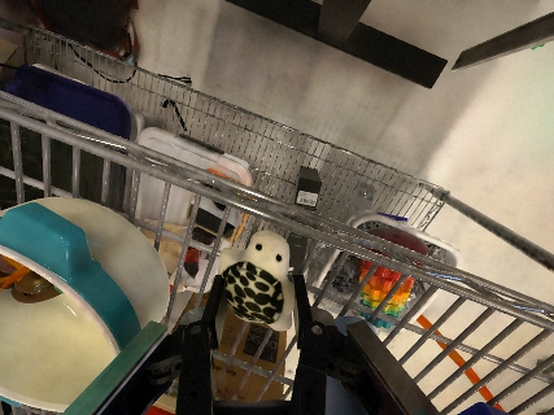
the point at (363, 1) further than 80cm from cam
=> No
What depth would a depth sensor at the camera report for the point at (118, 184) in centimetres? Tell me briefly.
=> Looks like 55.0cm.
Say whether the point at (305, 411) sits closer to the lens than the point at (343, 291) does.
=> Yes
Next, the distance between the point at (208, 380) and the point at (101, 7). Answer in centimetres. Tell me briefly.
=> Just about 97.1cm.
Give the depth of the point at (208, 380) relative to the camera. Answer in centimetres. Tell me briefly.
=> Estimated at 8.4cm.
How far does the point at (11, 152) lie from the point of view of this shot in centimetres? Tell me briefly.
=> That's 47.8cm.
